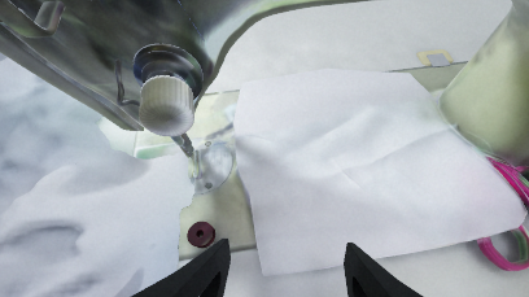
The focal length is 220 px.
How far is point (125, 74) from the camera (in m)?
0.097
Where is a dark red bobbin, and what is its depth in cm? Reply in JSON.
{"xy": [196, 231], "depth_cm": 18.1}
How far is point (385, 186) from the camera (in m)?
0.200
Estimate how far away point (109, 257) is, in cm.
17.2
